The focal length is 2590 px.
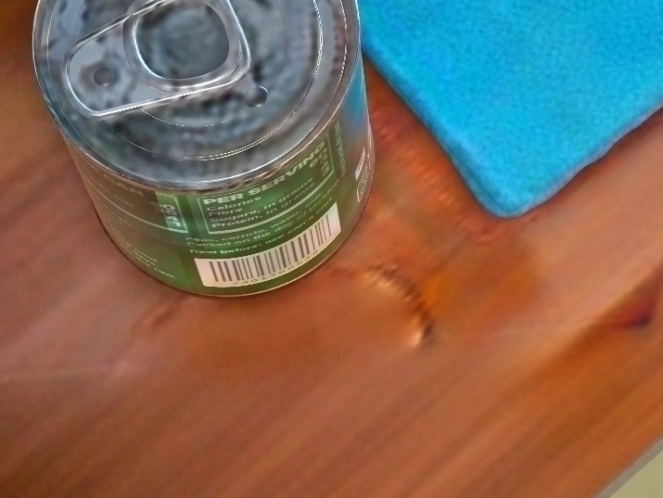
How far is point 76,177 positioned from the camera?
600mm

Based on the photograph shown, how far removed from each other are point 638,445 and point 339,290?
2.98 inches

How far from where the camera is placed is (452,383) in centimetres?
58.1

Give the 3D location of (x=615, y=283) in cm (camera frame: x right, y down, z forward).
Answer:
(6.4, 0.8, 58.6)

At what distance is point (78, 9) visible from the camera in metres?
0.530

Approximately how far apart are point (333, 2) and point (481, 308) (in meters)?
0.093

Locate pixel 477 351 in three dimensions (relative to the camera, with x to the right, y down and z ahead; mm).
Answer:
(33, 23, 583)

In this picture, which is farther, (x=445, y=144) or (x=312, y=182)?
(x=445, y=144)

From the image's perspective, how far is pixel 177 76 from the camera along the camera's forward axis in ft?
1.723

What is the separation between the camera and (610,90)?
1.941 feet

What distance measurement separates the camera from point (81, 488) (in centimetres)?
57.9

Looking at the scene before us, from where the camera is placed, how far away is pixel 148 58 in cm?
52.6

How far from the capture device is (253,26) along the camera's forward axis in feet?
1.730

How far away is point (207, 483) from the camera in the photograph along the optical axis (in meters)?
0.578

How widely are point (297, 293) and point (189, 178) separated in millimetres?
78

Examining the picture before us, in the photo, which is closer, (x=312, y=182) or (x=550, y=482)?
(x=312, y=182)

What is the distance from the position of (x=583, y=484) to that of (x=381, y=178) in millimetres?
85

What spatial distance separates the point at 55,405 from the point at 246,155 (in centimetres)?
9.7

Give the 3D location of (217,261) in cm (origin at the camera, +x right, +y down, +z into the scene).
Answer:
(-2.5, 0.3, 56.1)

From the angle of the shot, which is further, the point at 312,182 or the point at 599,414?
the point at 599,414

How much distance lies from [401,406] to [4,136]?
113 millimetres
